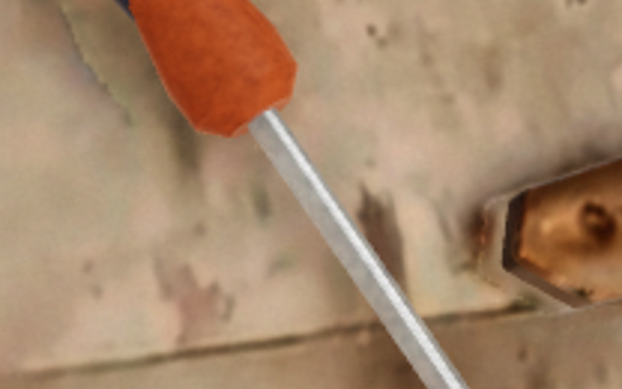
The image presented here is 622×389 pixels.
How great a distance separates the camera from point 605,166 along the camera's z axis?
0.213 meters

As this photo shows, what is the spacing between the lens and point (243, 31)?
0.216m

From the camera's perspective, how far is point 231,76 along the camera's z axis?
21.4 centimetres

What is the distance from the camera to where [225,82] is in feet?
0.703

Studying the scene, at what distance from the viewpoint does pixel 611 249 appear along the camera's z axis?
0.209m

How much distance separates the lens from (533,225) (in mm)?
208

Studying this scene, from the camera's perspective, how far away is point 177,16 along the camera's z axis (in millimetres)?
217

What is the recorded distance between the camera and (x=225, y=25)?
0.216 metres

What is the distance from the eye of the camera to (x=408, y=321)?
218 millimetres
